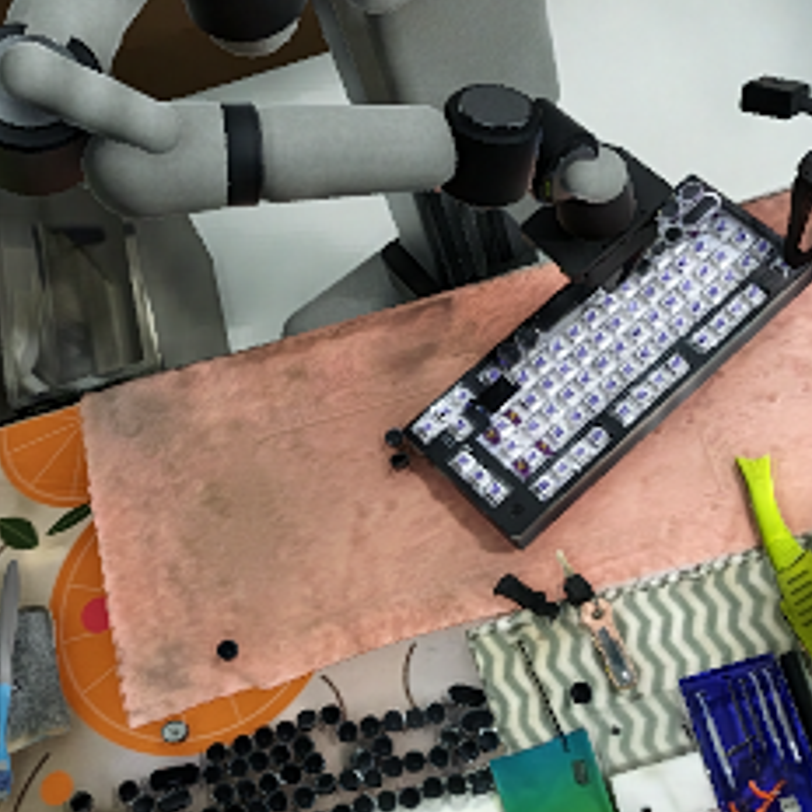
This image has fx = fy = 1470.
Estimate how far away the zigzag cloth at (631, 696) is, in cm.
107.6
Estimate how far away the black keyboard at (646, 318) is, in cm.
122.7
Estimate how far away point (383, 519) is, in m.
1.171
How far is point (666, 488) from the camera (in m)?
1.141
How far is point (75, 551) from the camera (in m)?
1.208
